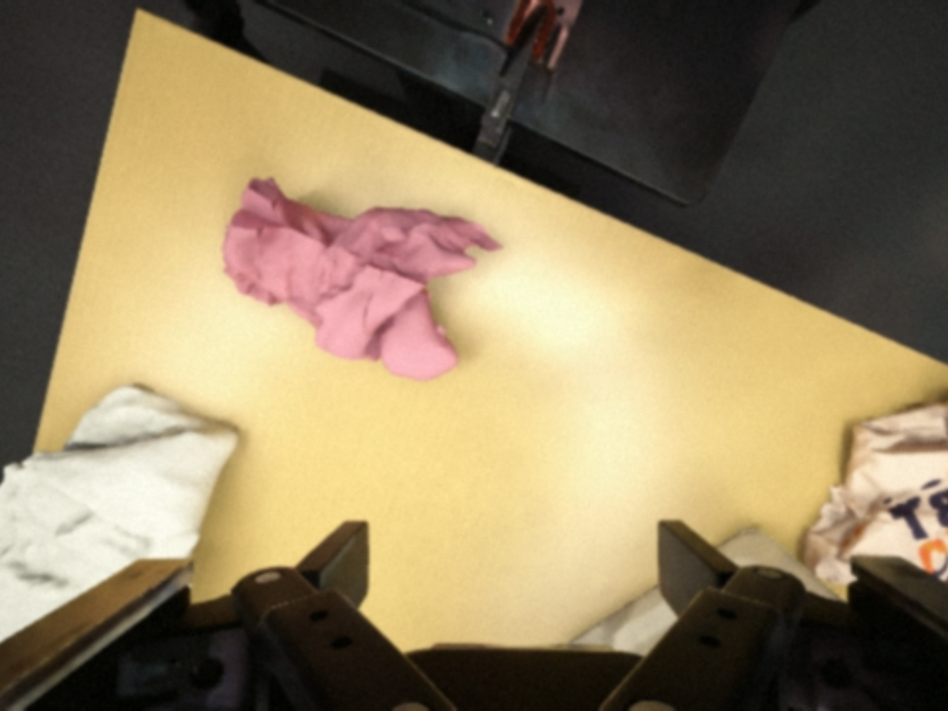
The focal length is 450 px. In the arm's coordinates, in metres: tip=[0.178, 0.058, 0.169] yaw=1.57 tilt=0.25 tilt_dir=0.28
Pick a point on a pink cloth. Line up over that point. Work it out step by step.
Pink cloth: at (287, 255)
Spot straight below the gripper: (486, 366)
Error right in the picture ≈ -0.143 m
Error up in the picture ≈ 0.094 m
Picture right, in the arm's axes = (cos(yaw), sin(yaw)) = (cos(1.57), sin(1.57)) = (0.001, 1.000)
Picture up, in the arm's axes = (-sin(yaw), cos(yaw)) = (-1.000, 0.001)
Move = error right × picture right + error up × picture up = -0.143 × (0.001, 1.000) + 0.094 × (-1.000, 0.001) = (-0.094, -0.143) m
Goal = tip + move = (0.178, 0.058) + (-0.094, -0.143) = (0.084, -0.085) m
Distance to move = √((-0.094)² + (-0.143)²) = 0.171 m
Lined up already (within 0.02 m)? 0.171 ≥ 0.02, so no
